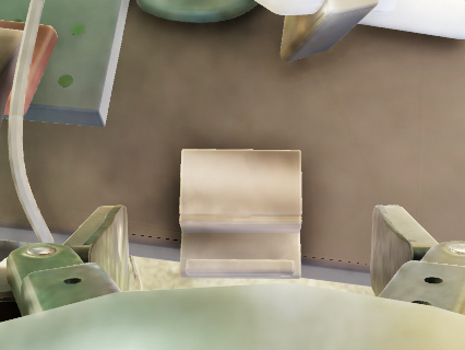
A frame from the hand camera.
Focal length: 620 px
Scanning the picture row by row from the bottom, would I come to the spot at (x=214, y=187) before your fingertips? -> no
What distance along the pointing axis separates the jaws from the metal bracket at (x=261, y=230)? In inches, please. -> 2.4
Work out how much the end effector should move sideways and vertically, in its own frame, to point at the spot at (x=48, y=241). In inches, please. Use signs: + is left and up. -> [2.8, -0.7]
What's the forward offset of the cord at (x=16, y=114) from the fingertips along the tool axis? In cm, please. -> 5.4
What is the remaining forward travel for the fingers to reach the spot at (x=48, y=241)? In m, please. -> 0.054
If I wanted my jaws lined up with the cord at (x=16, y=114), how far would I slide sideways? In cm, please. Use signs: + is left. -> 7.8
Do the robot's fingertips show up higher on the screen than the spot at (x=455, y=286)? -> yes
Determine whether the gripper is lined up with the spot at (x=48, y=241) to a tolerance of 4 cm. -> no
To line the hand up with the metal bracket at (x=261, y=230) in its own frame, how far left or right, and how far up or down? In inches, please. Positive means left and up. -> [-0.2, -0.6]
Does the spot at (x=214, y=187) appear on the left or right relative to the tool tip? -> left
